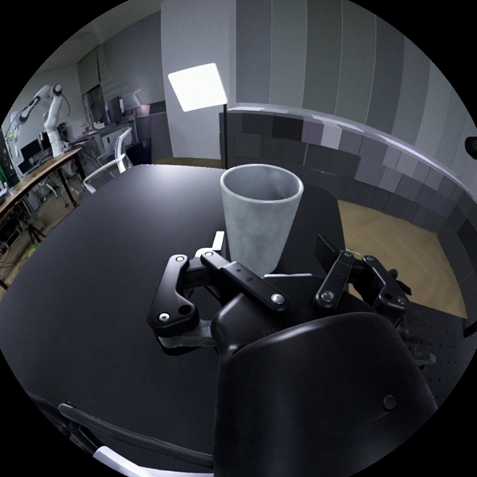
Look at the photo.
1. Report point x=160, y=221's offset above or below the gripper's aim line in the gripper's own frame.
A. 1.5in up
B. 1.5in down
B.
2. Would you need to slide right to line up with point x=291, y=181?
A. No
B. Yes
B.
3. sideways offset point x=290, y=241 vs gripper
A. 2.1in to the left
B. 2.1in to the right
B.
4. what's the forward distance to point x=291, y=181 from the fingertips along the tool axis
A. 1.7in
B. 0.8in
A.
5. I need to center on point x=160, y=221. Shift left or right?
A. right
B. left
B.
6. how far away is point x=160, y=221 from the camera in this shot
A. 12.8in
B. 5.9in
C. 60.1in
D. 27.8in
A.
